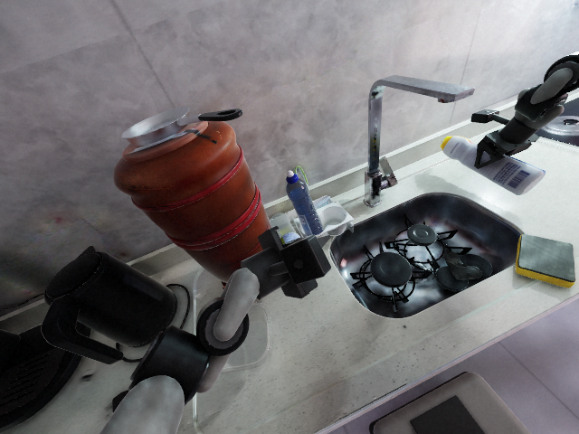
The burner cap located at (x=474, y=259) has a depth from the camera of 607mm.
The yellow capped cleaner bottle located at (x=523, y=180) has a depth from the camera of 523mm.
The black appliance located at (x=102, y=300) has a depth from the camera of 435mm.
The chrome tap located at (x=428, y=87) has a depth from the camera of 334mm.
The spot at (x=466, y=400) has a depth from the camera of 764mm.
The spot at (x=307, y=108) has a depth from the camera of 568mm.
